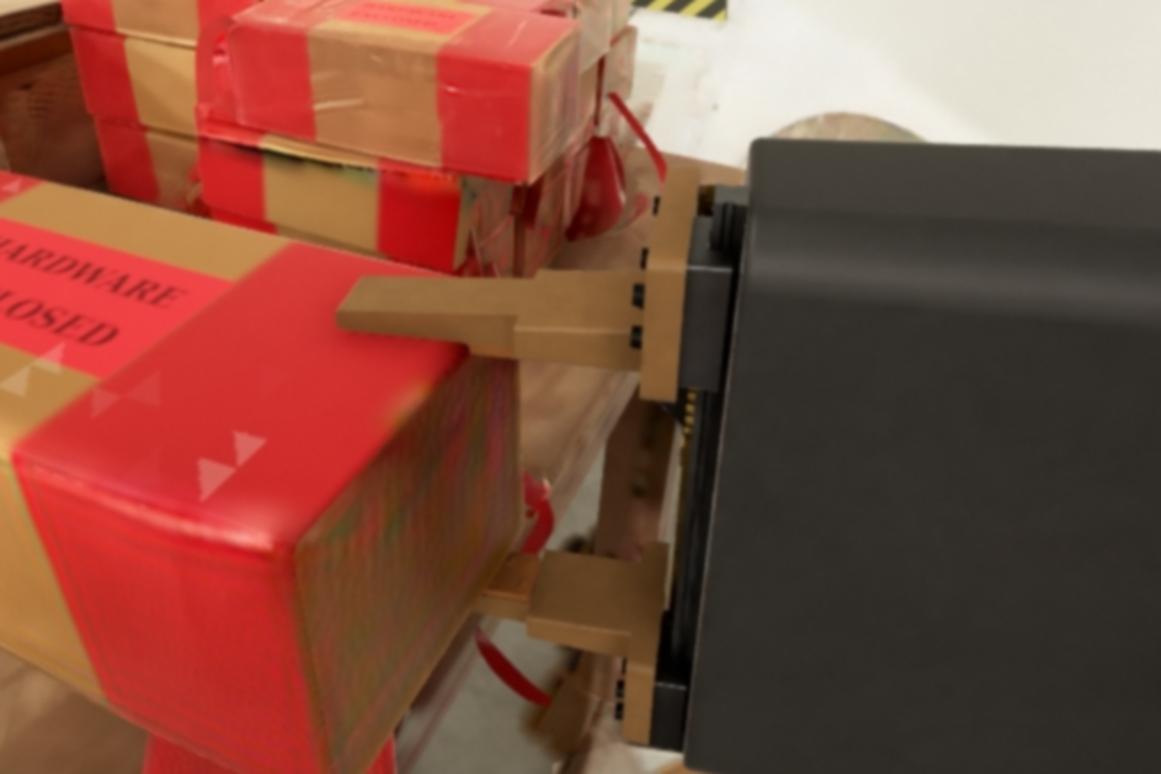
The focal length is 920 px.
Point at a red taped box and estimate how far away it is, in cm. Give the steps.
Pixel: (368, 57)
Endpoints: (195, 48), (577, 107)
Size in the image = √((577 - 195)² + (107 - 48)²) = 387 px
True size ≈ 20.8 cm
Distance = focal length × true size / size in the image = 920 × 20.8 / 387 = 49.4 cm
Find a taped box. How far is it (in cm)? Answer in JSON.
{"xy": [77, 397], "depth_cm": 16.1}
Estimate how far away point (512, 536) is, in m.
0.215
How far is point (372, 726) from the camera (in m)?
0.168
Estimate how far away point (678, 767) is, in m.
1.171
